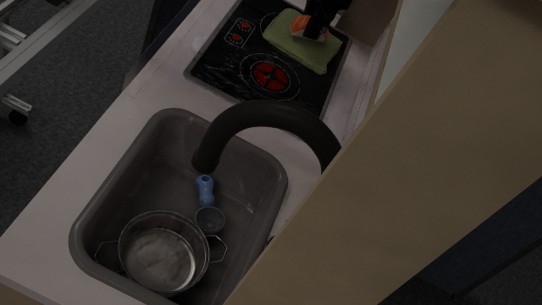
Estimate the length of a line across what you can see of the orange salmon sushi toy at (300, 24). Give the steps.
Physical span ≈ 3.2 cm
Edges: (299, 36), (301, 15)
Span in the image = √((301 - 299)² + (36 - 15)²) = 21 px
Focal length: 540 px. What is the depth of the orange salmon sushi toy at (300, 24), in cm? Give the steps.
Depth = focal length × physical span / span in the image = 540 × 3.2 / 21 = 82.3 cm
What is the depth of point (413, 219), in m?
0.288
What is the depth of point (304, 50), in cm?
82.3
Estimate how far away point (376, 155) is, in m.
0.266
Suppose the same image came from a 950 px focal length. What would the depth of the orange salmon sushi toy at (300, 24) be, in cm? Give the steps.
Depth = focal length × physical span / span in the image = 950 × 3.2 / 21 = 144.8 cm
